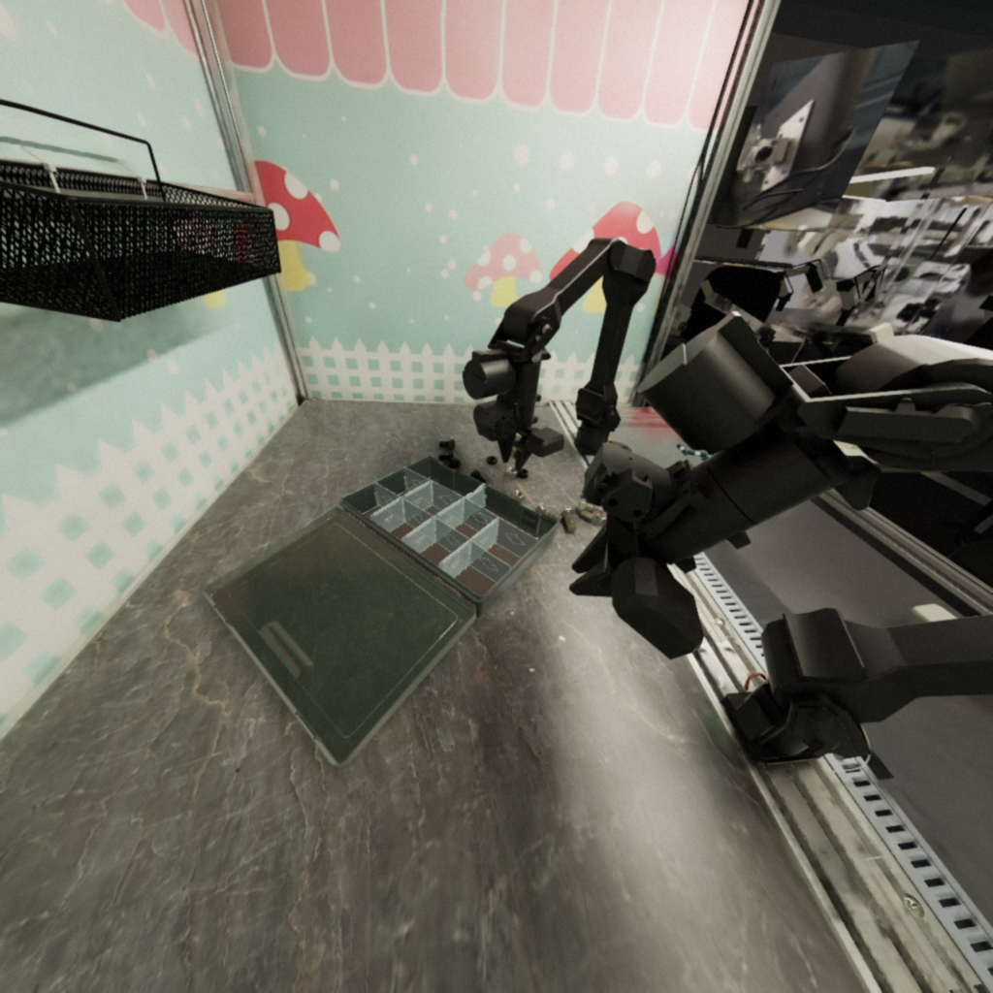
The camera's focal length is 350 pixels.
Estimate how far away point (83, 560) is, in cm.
43.4
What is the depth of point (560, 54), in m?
0.675
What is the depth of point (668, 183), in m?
0.809
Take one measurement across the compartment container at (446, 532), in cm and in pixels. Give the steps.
True span ~ 40.6 cm
Edge pixels: (269, 681), (512, 498)
Span in pixels = sqrt((512 - 269)**2 + (681 - 498)**2) = 304 px
